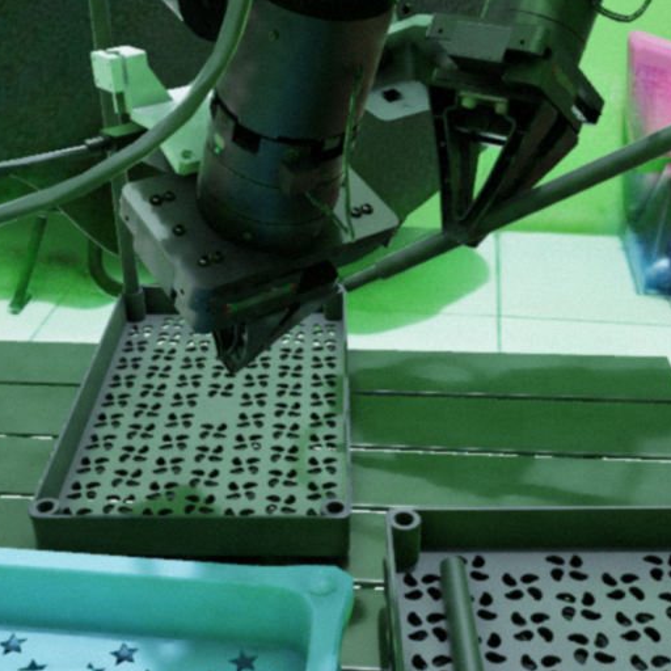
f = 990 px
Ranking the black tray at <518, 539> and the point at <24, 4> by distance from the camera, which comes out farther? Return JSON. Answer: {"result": "point at <24, 4>"}
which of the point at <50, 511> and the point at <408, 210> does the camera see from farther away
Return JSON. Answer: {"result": "point at <408, 210>"}
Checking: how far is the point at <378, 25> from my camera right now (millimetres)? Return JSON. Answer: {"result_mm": 331}
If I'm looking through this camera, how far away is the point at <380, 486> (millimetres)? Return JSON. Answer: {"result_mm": 583}
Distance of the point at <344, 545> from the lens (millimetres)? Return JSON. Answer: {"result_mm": 520}
